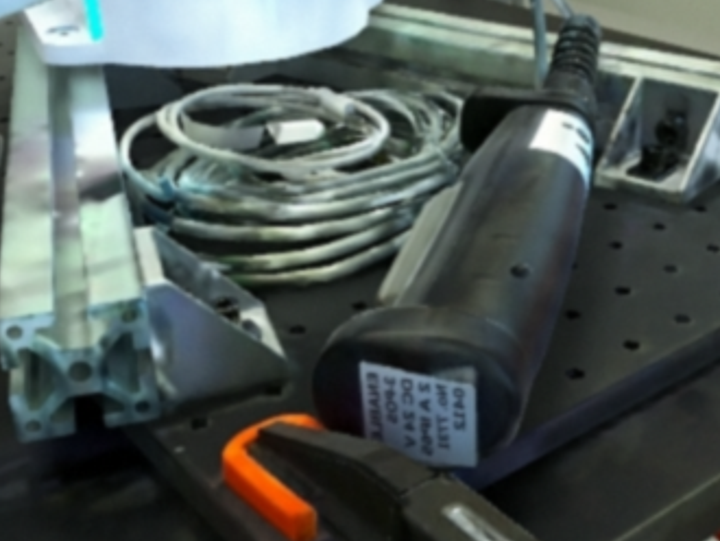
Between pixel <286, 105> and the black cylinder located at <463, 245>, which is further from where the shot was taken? pixel <286, 105>
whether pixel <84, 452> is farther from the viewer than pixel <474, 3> Nope.
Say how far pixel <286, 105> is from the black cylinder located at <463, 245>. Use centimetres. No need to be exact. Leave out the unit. 19
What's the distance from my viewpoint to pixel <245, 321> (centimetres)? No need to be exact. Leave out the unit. 34
